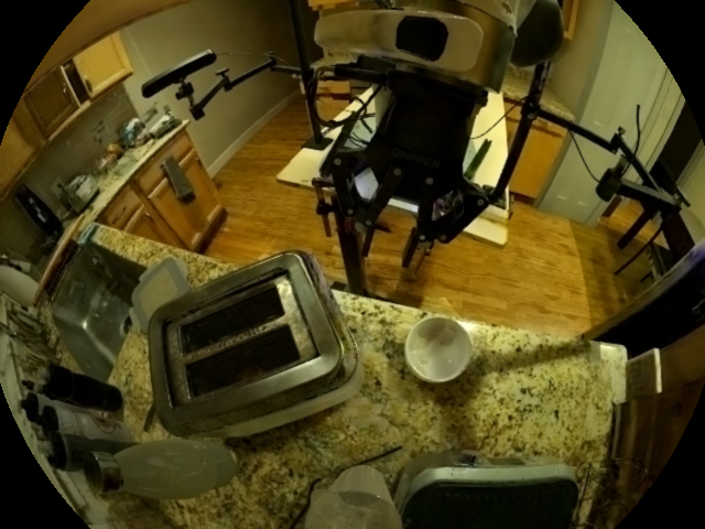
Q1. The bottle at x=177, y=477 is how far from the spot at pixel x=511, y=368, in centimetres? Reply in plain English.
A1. Around 53.6 cm.

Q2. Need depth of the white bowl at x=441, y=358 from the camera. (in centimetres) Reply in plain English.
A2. About 40.1 cm.

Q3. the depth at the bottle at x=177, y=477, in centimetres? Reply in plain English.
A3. It's about 17.2 cm away.

